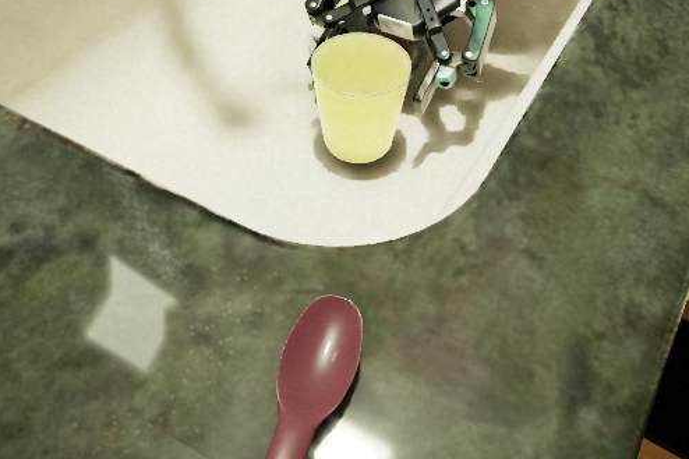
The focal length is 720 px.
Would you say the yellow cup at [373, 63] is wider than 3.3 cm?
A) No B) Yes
B)
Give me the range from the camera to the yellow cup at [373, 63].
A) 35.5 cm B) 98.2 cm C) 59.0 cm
C)
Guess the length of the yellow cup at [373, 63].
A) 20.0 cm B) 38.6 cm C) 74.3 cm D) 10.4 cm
D)
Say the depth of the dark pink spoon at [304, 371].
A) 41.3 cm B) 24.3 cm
B)
